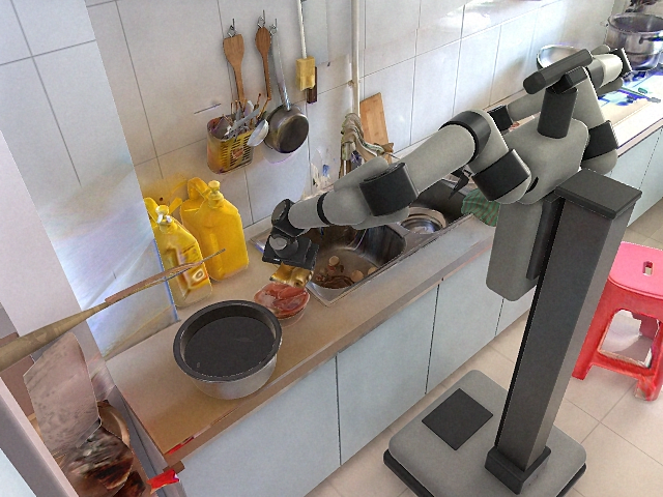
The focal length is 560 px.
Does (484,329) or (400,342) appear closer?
(400,342)

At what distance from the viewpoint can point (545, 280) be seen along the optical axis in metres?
1.256

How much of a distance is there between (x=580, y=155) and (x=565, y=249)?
0.201m

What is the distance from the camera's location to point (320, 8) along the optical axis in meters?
1.612

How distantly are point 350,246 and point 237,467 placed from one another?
861mm

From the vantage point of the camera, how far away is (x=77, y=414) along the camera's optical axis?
111.6cm

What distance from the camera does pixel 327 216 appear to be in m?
1.001

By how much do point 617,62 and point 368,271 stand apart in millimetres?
976

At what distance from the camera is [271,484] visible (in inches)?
64.15

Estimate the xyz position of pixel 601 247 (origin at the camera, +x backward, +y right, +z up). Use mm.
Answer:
(-1110, 536, 1)

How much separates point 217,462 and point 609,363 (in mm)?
1547

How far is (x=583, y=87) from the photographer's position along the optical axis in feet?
3.878

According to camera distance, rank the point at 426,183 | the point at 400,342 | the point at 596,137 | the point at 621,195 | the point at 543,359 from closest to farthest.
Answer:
the point at 426,183 < the point at 621,195 < the point at 596,137 < the point at 543,359 < the point at 400,342

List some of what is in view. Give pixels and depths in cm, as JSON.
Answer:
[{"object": "black lined silver cooking pot", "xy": [247, 333], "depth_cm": 137.7}, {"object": "yellow brush", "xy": [303, 71], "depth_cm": 163.7}, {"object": "pale pinkish-grey slab", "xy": [57, 381], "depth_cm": 110.7}, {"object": "long thin rod", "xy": [22, 343], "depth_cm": 110.2}]

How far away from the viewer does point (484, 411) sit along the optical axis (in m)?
1.903

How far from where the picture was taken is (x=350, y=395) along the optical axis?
169.5 cm

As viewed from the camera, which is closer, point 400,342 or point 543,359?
point 543,359

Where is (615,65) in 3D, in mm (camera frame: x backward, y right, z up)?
(-1295, 659, 424)
